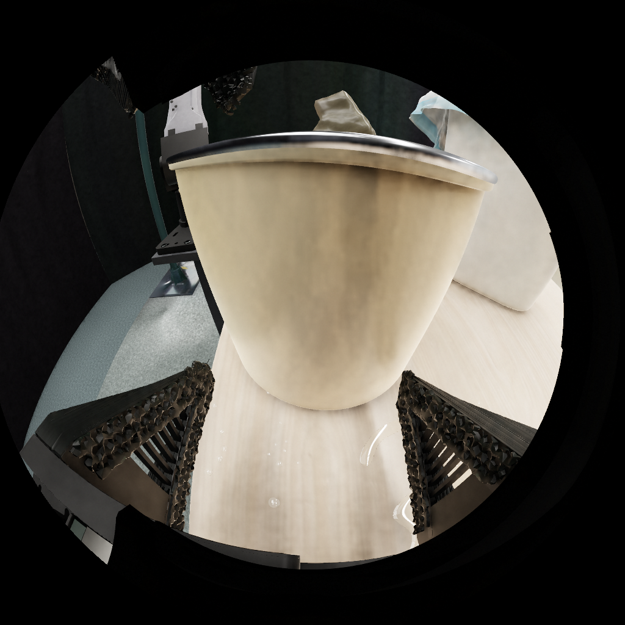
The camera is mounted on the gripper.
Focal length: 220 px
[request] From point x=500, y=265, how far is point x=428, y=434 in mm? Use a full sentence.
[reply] A straight line from point x=500, y=265 to point x=428, y=434 would be 214mm long.
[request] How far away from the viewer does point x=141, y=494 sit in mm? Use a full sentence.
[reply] The distance between the lens and point x=141, y=494 is 38mm.
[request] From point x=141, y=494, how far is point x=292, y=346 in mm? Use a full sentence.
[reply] The direct distance between point x=141, y=494 and point x=292, y=346 works out to 76mm.
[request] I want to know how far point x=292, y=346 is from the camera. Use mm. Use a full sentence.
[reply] Point x=292, y=346 appears at a camera distance of 80mm.
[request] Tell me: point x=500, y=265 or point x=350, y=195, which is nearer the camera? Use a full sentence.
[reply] Measured from the camera, the closer of point x=500, y=265 and point x=350, y=195 is point x=350, y=195.
